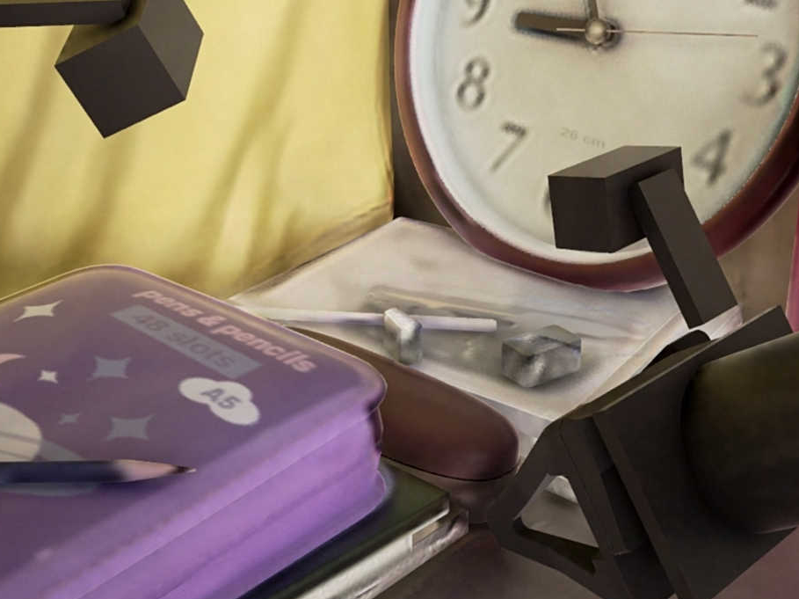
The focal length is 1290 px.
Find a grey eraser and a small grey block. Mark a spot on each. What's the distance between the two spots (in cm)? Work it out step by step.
Grey eraser: at (406, 347), depth ≈ 57.8 cm
Small grey block: at (540, 345), depth ≈ 56.2 cm
Gap in the image plane ≈ 5.8 cm
Depth gap = 57.8 − 56.2 = 1.6 cm
Total distance = √(gap in the image plane² + depth gap²) = √(5.8² + 1.6²) = 6.0 cm
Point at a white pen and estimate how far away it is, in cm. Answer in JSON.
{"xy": [272, 314], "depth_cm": 62.8}
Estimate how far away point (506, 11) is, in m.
0.70
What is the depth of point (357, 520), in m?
0.46
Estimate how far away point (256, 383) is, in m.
0.46
